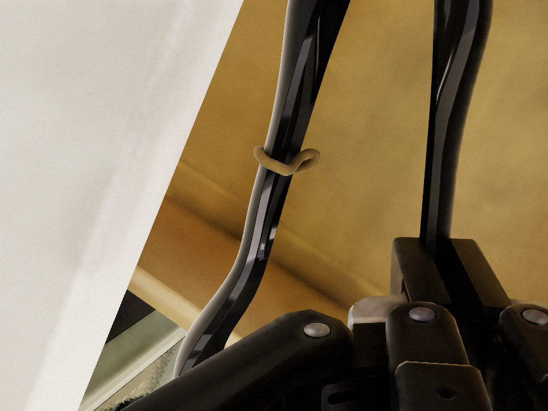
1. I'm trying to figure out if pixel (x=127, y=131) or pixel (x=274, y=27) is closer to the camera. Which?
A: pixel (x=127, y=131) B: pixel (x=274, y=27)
A
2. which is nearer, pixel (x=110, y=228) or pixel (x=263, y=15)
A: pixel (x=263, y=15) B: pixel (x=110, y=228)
B
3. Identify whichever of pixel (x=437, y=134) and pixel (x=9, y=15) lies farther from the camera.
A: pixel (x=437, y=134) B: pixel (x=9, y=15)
B
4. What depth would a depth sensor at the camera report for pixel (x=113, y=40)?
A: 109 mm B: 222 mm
B
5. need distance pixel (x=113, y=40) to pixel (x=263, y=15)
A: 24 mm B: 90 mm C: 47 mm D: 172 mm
D
